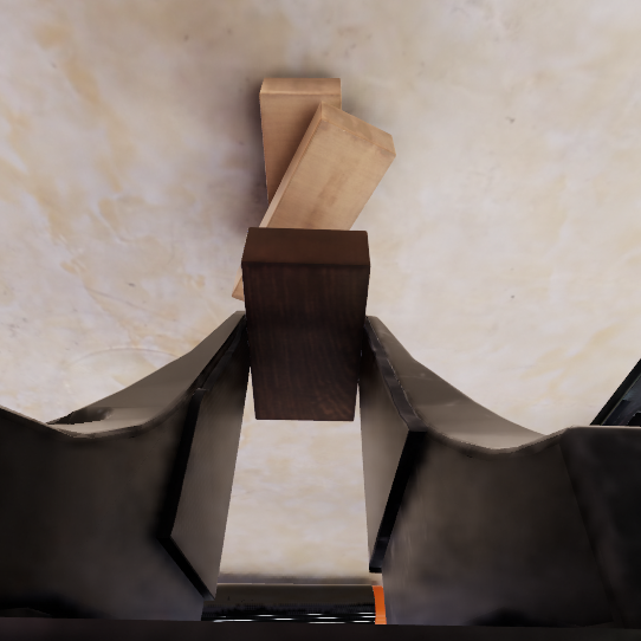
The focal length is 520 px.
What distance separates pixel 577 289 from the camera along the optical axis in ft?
0.74

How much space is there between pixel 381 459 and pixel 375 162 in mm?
90

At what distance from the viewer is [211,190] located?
19.5cm

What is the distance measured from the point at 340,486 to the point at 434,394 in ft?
0.89

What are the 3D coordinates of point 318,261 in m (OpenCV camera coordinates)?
(0.000, -0.014, 0.119)

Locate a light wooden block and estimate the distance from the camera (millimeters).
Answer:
[342,188], 159 millimeters

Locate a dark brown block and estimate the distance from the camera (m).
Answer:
(310, 302), 0.127 m

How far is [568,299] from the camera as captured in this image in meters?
0.23

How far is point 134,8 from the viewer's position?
15.2 centimetres

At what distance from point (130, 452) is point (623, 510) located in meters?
0.05

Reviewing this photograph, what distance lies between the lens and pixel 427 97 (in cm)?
16.9

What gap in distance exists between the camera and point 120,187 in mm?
195

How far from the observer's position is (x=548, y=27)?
0.501 feet

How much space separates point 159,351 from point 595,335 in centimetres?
21.1

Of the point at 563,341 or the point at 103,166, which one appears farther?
the point at 563,341

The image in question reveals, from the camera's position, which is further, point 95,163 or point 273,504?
point 273,504

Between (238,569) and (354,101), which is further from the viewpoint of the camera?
(238,569)

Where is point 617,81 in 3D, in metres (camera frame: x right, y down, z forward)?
(0.099, -0.080, 0.163)

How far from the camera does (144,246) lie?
21.4 centimetres
